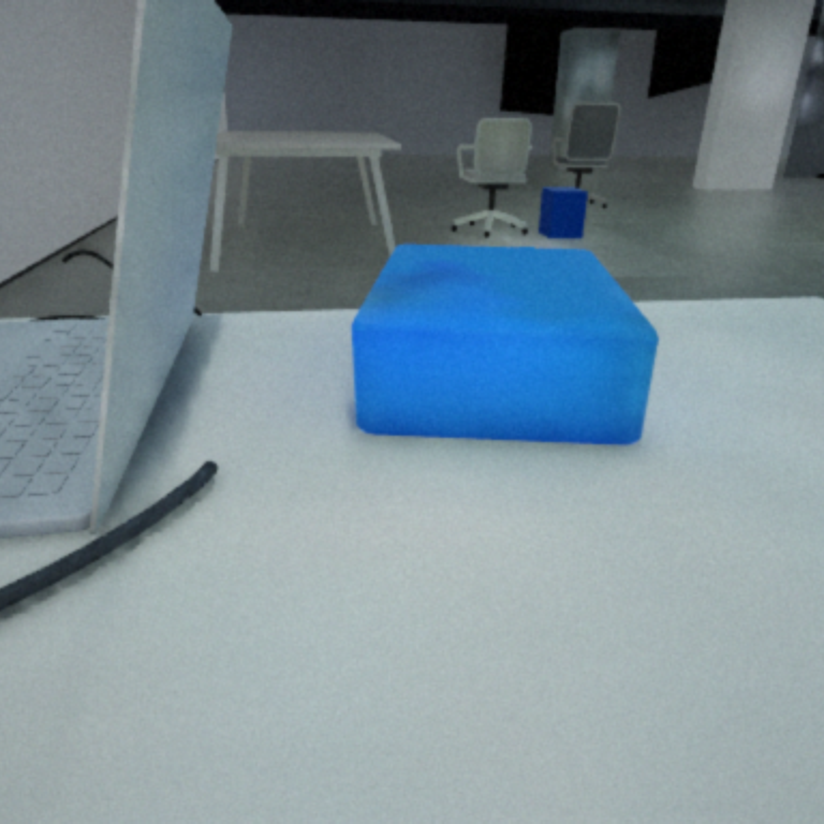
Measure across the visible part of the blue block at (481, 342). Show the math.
Actual size ≈ 19.2 cm
Endpoints: (352, 337), (656, 349)
Size in pixels = √((656 − 352)² + (349 − 337)²) = 304 px
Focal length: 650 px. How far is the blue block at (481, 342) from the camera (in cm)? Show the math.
Distance from the camera = focal length × actual size ÷ size in pixels = 650 × 19.2 ÷ 304 = 41.1 cm
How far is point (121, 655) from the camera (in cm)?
26.7
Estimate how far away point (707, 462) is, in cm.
42.2
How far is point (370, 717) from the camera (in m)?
0.242
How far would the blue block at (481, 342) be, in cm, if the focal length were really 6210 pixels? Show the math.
Distance from the camera = focal length × actual size ÷ size in pixels = 6210 × 19.2 ÷ 304 = 392.2 cm
